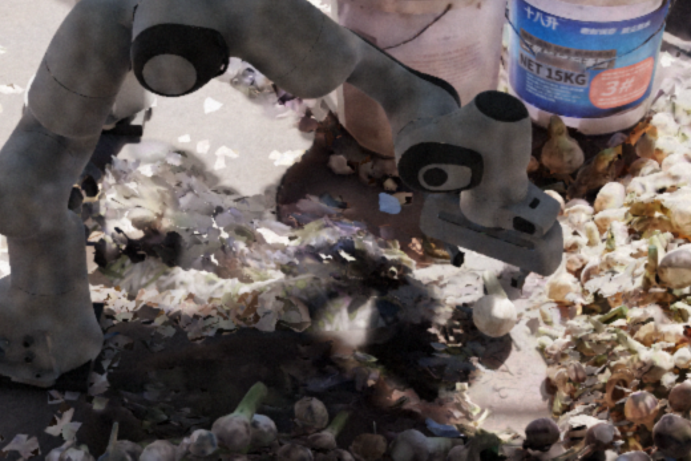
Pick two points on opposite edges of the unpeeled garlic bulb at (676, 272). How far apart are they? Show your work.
True span ~ 5.6 cm
Endpoints: (676, 250), (676, 289)
Apparent span = 289 - 250 = 39 px
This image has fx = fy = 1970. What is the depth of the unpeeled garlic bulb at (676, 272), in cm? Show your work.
Distance from the camera = focal length * true span / apparent span = 1970 * 5.6 / 39 = 282.9 cm
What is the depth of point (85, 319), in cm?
282.9
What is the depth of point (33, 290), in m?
2.765
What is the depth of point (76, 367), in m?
2.843
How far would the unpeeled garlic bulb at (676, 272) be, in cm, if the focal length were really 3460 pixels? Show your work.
Distance from the camera = focal length * true span / apparent span = 3460 * 5.6 / 39 = 496.8 cm
